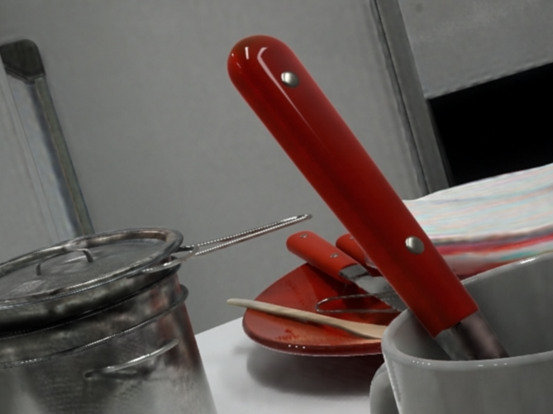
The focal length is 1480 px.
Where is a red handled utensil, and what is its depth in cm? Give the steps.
Pixel: (364, 187)
Edges: (341, 223), (391, 186)
Apparent size = √((391 - 341)² + (223 - 186)²) = 62 px
Actual size ≈ 1.5 cm
Depth = focal length · actual size / apparent size = 1480 · 1.5 / 62 = 35.8 cm
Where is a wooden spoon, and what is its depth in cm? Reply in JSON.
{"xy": [377, 333], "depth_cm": 69.0}
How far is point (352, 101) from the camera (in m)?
1.51
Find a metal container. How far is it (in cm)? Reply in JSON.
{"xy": [152, 395], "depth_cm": 59.0}
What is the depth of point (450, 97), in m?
1.48
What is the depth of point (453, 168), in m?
1.50
